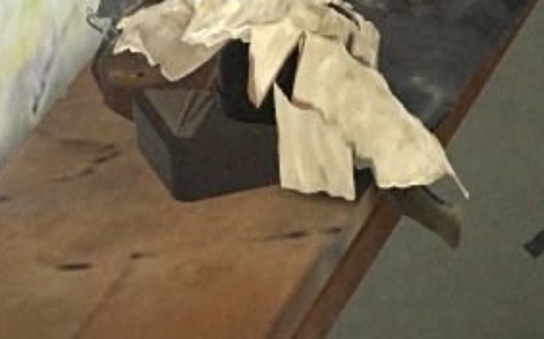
* **pixel (x=191, y=64) depth estimate (m):** 3.6
* **range to the crumpled beige cloth seen at (x=340, y=64) (m):** 3.6
* **depth of pixel (x=519, y=2) (m):** 3.9
* **spatial distance pixel (x=191, y=64) to pixel (x=519, y=2) (m):** 0.5
* **pixel (x=375, y=128) distance from lens (m):** 3.5
* **depth reading for pixel (x=344, y=126) (m):** 3.5
* **pixel (x=186, y=191) depth (m):** 3.6
* **3D distance between pixel (x=170, y=164) and pixel (x=375, y=128) (m):** 0.2
